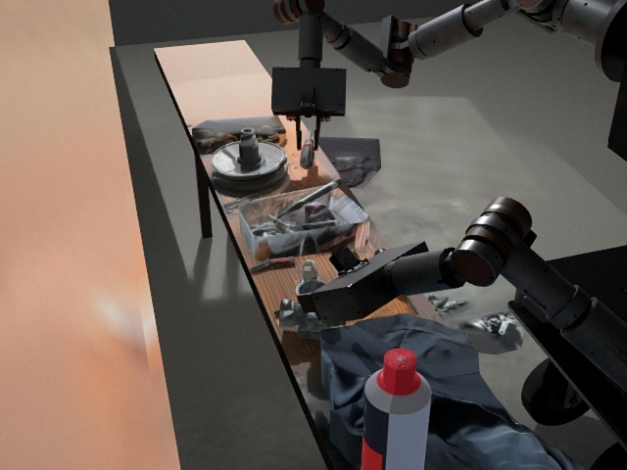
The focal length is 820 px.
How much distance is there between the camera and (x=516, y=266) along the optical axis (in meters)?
0.919

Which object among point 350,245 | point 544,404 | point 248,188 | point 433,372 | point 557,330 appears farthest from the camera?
point 544,404

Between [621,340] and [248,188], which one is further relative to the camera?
[248,188]

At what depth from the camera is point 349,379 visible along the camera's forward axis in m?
1.066

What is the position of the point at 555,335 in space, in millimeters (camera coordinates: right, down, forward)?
(494, 205, 1676)

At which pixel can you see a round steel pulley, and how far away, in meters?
(261,157), 1.622 meters

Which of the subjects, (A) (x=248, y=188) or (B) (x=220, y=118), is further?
(B) (x=220, y=118)

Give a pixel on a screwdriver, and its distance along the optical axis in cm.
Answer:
[309, 141], 163.2 cm

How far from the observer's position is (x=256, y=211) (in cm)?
144.2

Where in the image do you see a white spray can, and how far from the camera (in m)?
(392,418), 0.803 m

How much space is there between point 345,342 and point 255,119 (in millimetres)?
758

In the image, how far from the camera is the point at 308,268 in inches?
46.57

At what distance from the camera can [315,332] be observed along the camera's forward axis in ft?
3.899

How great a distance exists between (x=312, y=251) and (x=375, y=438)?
57.5 cm

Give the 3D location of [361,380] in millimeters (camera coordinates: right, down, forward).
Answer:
(62, 186, 1050)

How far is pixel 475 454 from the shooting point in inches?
38.16

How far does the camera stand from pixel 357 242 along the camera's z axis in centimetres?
138.7

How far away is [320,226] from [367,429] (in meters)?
0.602

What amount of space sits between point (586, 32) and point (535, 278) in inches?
30.80

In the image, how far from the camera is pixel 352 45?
171.8 cm
